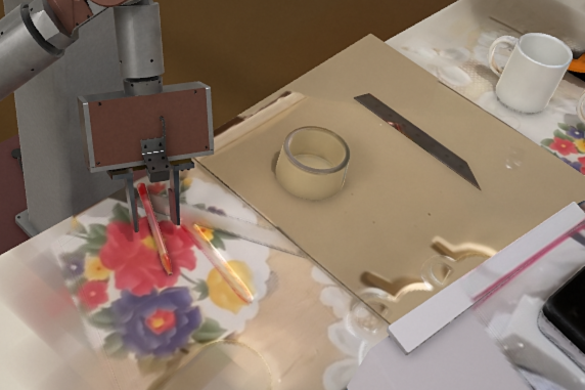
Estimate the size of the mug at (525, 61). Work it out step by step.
Actual span ~ 11.6 cm
Edges: (503, 103), (542, 33)
Apparent span = sqrt((542 - 503)**2 + (103 - 33)**2) = 80 px
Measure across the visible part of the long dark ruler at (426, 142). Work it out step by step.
Actual span ~ 21.0 cm
Edges: (361, 95), (474, 176)
Apparent span = sqrt((474 - 361)**2 + (176 - 95)**2) = 139 px
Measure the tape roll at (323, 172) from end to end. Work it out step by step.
Actual span ~ 10.3 cm
Edges: (304, 198), (322, 127)
Apparent span = sqrt((322 - 304)**2 + (198 - 127)**2) = 73 px
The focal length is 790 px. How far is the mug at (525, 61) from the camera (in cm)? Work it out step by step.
Distance = focal length * actual span / apparent span = 790 * 11.6 / 80 = 114.5 cm
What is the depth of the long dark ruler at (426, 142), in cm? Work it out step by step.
Distance = focal length * actual span / apparent span = 790 * 21.0 / 139 = 119.4 cm
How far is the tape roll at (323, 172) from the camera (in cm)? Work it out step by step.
Distance = focal length * actual span / apparent span = 790 * 10.3 / 73 = 111.5 cm
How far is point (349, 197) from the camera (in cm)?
106.8
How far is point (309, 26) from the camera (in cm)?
261.6
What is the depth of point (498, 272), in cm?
68.7
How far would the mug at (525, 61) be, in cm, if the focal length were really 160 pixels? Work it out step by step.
Distance = focal length * actual span / apparent span = 160 * 11.6 / 80 = 23.2 cm
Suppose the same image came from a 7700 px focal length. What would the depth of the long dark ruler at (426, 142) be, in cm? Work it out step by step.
Distance = focal length * actual span / apparent span = 7700 * 21.0 / 139 = 1163.3 cm
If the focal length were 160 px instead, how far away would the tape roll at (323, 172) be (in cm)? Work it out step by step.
Distance = focal length * actual span / apparent span = 160 * 10.3 / 73 = 22.6 cm
